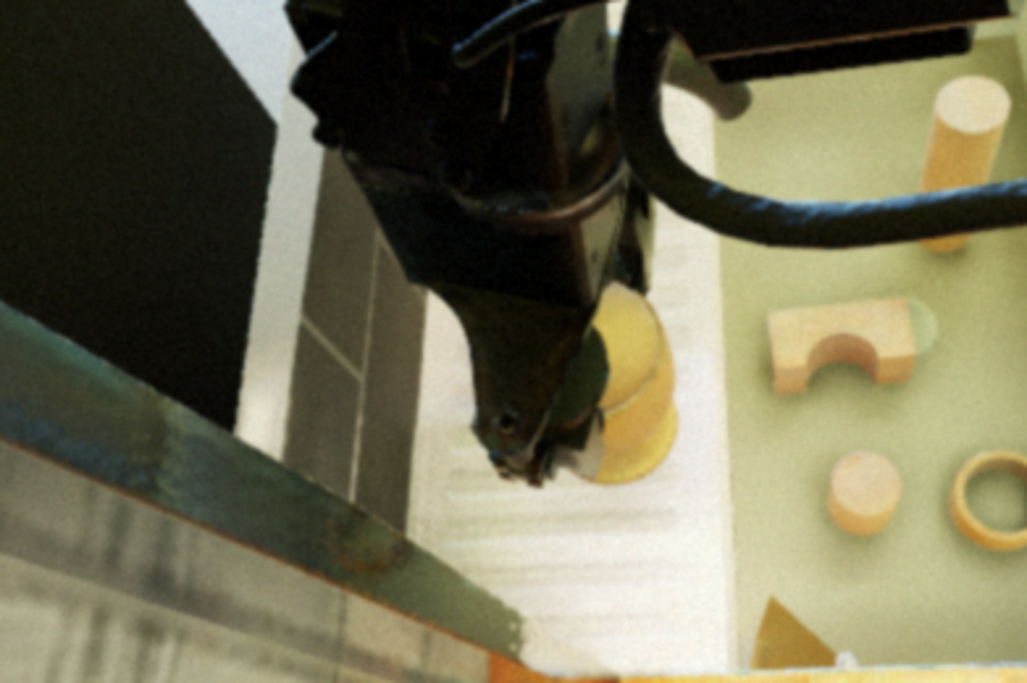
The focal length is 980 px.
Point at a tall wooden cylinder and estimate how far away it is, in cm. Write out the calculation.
Position in the image: (967, 122)
Endpoints: (930, 131), (997, 144)
Span in the image = √((997 - 930)² + (144 - 131)²) = 68 px
Actual span ≈ 2.7 cm
Depth = focal length · actual span / span in the image = 980 · 2.7 / 68 = 38.9 cm
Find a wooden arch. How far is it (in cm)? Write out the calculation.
Position in the image: (886, 358)
Endpoints: (769, 353), (913, 338)
Span in the image = √((913 - 769)² + (353 - 338)²) = 145 px
Actual span ≈ 6.3 cm
Depth = focal length · actual span / span in the image = 980 · 6.3 / 145 = 42.6 cm
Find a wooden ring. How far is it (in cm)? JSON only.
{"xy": [1002, 461], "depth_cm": 41.6}
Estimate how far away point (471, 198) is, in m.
0.177
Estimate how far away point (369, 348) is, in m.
0.336
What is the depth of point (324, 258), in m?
0.306
